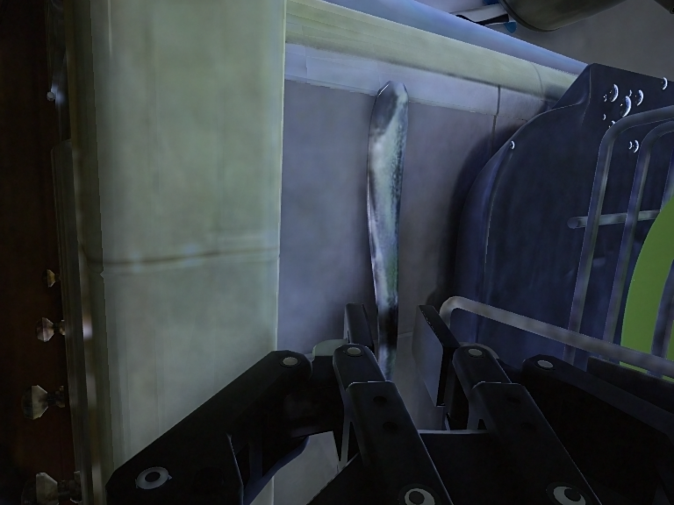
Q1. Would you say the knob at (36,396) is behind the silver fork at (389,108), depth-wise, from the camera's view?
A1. Yes

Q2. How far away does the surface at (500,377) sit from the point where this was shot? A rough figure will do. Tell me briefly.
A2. The surface at (500,377) sits about 12 cm away.

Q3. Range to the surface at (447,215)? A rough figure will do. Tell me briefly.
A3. Close to 20 cm.

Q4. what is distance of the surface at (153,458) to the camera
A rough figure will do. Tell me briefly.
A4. Maybe 8 cm.

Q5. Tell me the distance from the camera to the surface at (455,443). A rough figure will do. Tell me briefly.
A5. 10 cm from the camera.

